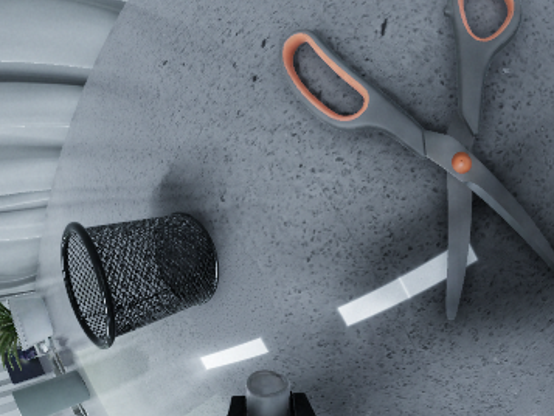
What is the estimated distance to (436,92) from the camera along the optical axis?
0.123 metres

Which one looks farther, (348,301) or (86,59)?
(86,59)

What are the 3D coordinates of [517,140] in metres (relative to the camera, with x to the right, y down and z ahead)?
(0.118, -0.033, 0.103)

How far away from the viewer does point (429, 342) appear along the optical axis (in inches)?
5.28

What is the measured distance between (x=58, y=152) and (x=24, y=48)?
10.24 inches

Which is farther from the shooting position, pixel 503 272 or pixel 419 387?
pixel 419 387

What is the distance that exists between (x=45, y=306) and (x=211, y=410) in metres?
0.844

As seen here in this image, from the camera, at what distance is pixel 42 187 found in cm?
45.5

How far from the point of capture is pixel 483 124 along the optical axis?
0.368ft

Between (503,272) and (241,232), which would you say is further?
(241,232)

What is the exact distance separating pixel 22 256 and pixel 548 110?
40.48 inches

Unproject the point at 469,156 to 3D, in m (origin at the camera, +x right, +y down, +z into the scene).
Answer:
(0.091, -0.024, 0.113)

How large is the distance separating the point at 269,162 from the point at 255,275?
78 mm

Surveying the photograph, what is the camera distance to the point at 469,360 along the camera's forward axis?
0.121 meters

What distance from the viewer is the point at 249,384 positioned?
0.085 metres

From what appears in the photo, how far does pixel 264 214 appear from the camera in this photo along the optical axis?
18.6 centimetres

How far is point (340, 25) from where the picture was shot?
14.4cm
